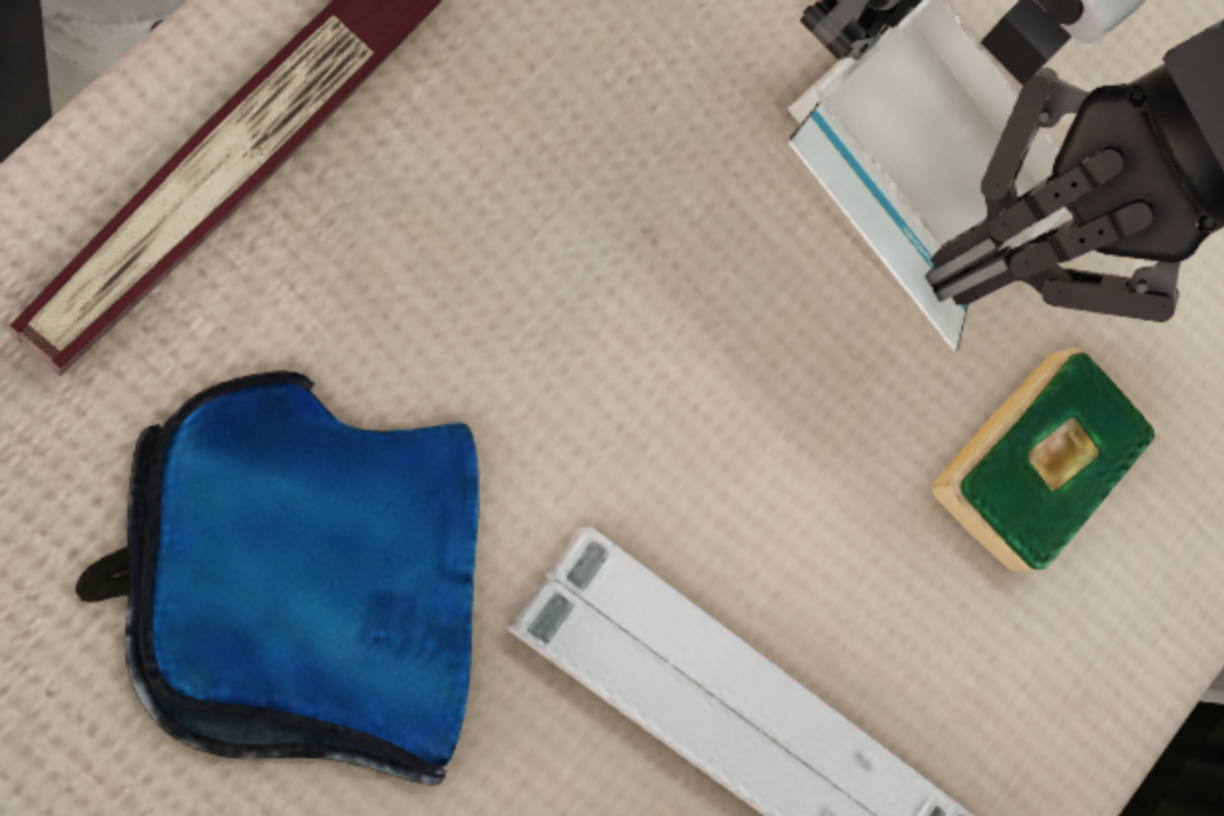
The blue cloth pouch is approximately 5.9 inches in width.
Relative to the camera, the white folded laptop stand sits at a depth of 30.5 inches.
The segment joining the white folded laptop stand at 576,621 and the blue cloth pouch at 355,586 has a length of 4.0 inches.
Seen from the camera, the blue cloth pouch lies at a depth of 29.0 inches.
